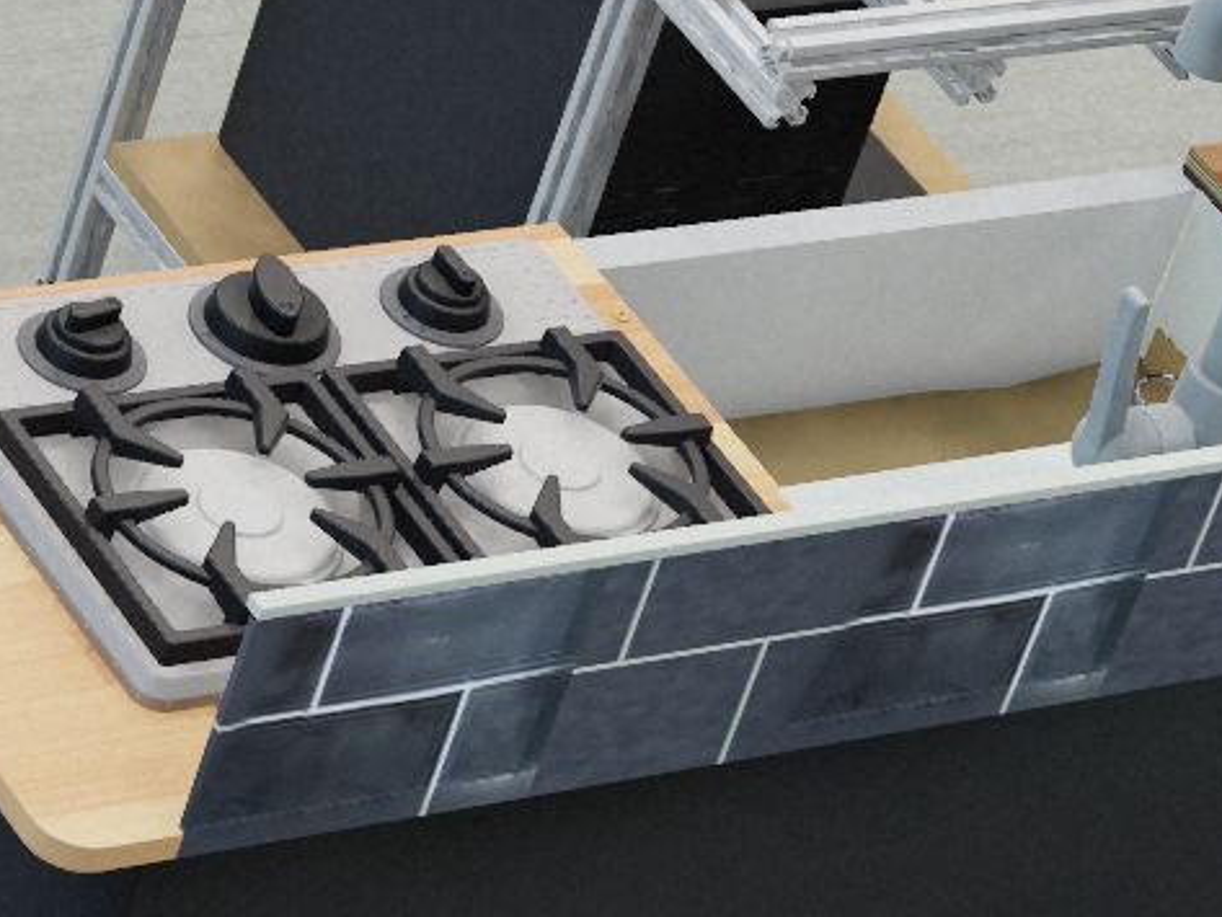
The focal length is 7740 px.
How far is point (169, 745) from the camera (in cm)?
265.2
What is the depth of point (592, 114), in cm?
327.4
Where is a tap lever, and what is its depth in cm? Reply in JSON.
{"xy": [1127, 432], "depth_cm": 288.4}
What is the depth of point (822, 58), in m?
3.18
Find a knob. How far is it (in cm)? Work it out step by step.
Pixel: (254, 321)
Endpoints: (226, 276), (311, 361)
Span in pixels = sqrt((311 - 226)^2 + (361 - 276)^2) = 120 px
True span: about 4.6 cm
Depth = focal length * true span / span in pixels = 7740 * 4.6 / 120 = 296.7 cm
